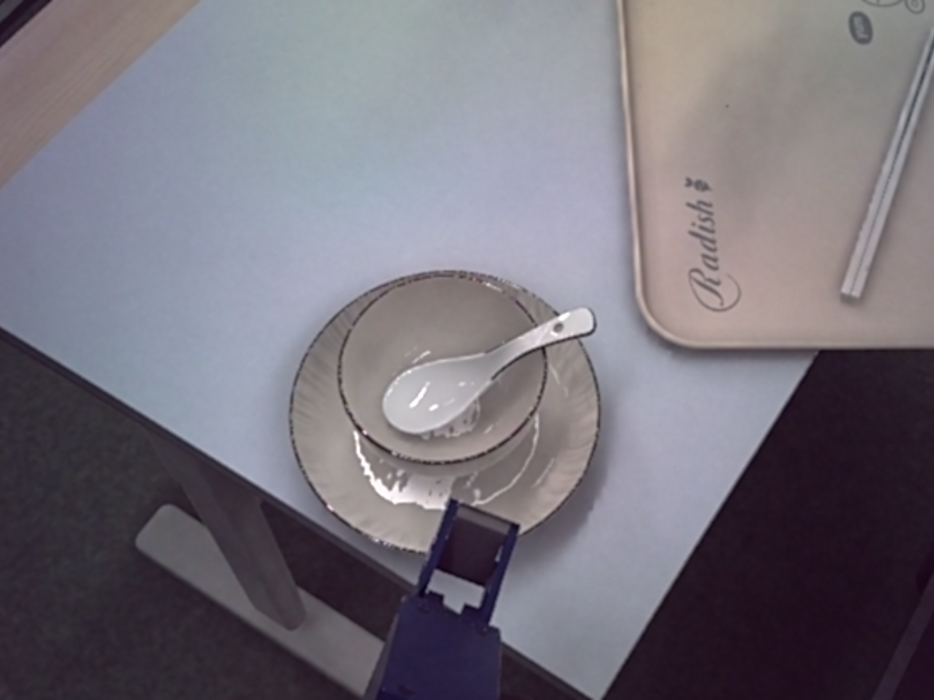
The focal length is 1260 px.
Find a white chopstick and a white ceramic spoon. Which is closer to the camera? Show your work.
White chopstick: at (894, 182), depth: about 84.2 cm
White ceramic spoon: at (437, 381), depth: about 73.1 cm
Comparison: 73.1 < 84.2
Closer to the camera: white ceramic spoon
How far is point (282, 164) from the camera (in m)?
0.84
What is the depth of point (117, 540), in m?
1.40
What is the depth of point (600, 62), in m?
0.89
